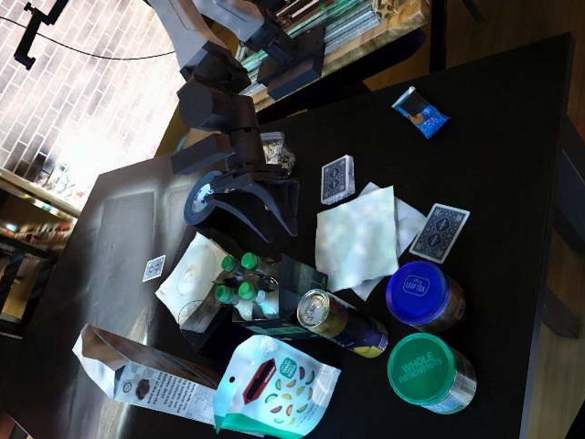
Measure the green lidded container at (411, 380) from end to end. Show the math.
Actual size ≈ 8.6 cm
Endpoints: (422, 332), (422, 405)
Apparent size = 405 - 332 = 73 px
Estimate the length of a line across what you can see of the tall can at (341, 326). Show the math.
Actual size ≈ 5.4 cm
Endpoints: (334, 342), (351, 306)
Apparent size = sqrt((351 - 334)^2 + (342 - 306)^2) = 40 px
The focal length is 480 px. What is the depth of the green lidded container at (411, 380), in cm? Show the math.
Distance from the camera = focal length * actual size / apparent size = 480 * 8.6 / 73 = 56.5 cm
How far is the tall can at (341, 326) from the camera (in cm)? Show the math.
Distance from the camera = focal length * actual size / apparent size = 480 * 5.4 / 40 = 64.8 cm
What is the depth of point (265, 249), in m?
1.009
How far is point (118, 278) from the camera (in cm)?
146.8
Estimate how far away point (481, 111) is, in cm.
76.7
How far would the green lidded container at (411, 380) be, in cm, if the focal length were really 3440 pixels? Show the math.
Distance from the camera = focal length * actual size / apparent size = 3440 * 8.6 / 73 = 405.3 cm
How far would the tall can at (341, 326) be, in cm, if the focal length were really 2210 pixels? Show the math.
Distance from the camera = focal length * actual size / apparent size = 2210 * 5.4 / 40 = 298.4 cm
